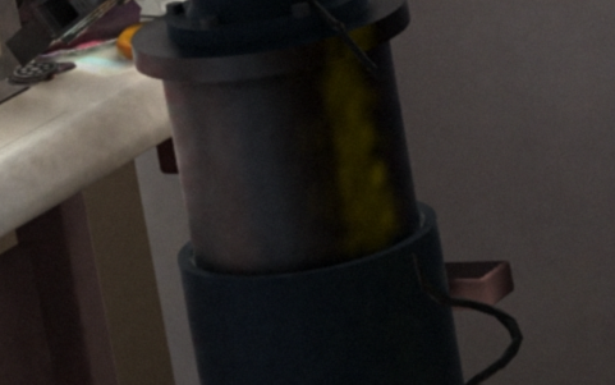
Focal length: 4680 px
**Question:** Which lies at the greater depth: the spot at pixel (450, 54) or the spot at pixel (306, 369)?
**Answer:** The spot at pixel (450, 54).

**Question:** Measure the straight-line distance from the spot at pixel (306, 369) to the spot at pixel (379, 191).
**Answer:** Approx. 0.11 meters.

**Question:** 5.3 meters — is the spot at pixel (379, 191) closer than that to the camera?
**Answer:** Yes.

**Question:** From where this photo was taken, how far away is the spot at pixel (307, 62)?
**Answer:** Approx. 2.64 meters.

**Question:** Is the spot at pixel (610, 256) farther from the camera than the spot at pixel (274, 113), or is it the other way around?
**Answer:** The spot at pixel (610, 256).

